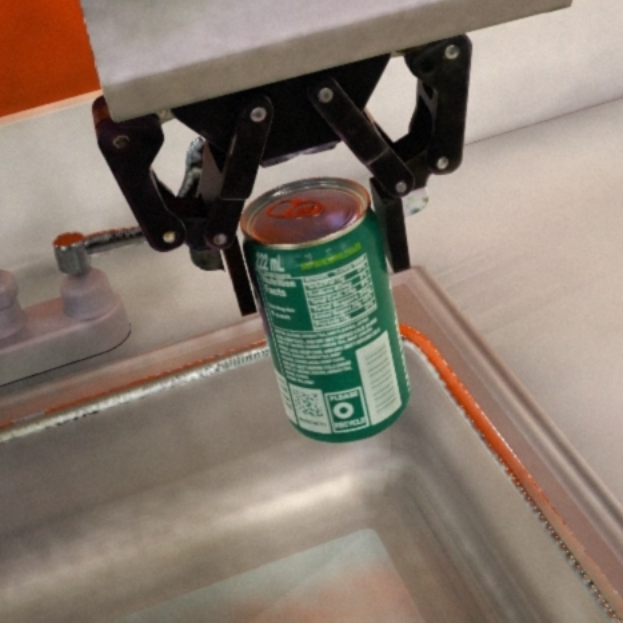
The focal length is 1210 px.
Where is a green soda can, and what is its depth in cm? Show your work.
Pixel: (339, 391)
Opposite edges: (296, 180), (361, 439)
Apparent size = √((361 − 296)² + (439 − 180)²) = 267 px
Real size ≈ 11.3 cm
Distance = focal length × real size ÷ apparent size = 1210 × 11.3 ÷ 267 = 51.2 cm
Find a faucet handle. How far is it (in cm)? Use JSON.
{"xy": [72, 247], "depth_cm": 66.5}
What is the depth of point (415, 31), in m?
0.33
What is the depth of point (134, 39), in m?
0.32
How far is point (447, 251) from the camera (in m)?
0.73
